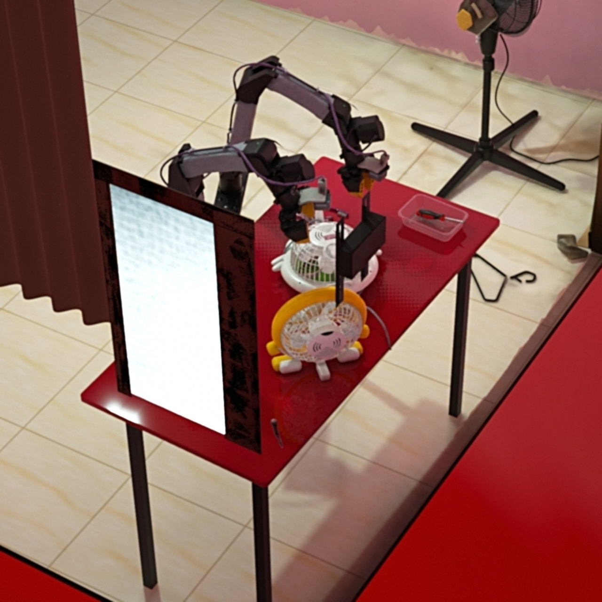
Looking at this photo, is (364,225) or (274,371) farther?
(274,371)

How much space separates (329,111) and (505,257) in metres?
1.380

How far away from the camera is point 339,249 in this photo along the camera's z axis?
4058mm

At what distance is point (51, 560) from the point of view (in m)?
4.925

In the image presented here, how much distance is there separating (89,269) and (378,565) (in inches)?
54.78

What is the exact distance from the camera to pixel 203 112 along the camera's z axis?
6.536 m

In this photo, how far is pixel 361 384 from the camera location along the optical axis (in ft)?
17.853

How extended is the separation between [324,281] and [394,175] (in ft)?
5.612

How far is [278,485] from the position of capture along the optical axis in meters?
5.130

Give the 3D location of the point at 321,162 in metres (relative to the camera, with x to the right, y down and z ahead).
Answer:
(0.060, -0.401, 5.099)

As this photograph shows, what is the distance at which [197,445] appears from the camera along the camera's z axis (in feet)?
13.961

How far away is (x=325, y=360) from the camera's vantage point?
4474 millimetres

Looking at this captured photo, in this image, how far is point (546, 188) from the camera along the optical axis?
6170 millimetres

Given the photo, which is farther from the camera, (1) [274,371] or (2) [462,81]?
(2) [462,81]

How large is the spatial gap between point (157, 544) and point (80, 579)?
0.241 m

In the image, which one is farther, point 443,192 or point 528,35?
point 528,35

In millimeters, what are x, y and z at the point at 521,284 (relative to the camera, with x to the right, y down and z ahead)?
(729, -55, 5788)
